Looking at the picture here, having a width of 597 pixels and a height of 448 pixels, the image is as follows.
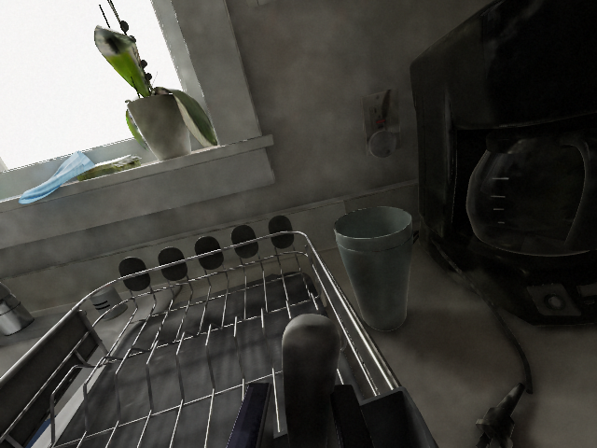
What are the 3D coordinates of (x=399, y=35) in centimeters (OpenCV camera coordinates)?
(18.2, -33.9, 44.6)

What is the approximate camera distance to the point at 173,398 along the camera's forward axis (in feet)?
0.893

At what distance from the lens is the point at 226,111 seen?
1.536 ft

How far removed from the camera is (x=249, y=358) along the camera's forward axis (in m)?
0.298

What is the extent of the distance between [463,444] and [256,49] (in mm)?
592

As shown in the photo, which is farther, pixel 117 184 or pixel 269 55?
pixel 117 184

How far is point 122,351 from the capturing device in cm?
35.6

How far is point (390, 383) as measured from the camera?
140mm

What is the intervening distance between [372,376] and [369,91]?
475mm

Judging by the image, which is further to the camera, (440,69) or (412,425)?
(440,69)

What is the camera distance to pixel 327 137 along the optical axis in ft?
1.662

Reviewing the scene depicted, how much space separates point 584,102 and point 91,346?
59.3 centimetres

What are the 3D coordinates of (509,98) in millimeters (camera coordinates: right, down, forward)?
(192, -114, 225)

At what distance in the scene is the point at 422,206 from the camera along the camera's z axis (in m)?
0.434

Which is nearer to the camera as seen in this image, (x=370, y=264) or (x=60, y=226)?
(x=370, y=264)

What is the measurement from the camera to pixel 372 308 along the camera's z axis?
0.303 metres

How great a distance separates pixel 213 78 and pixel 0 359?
652 mm
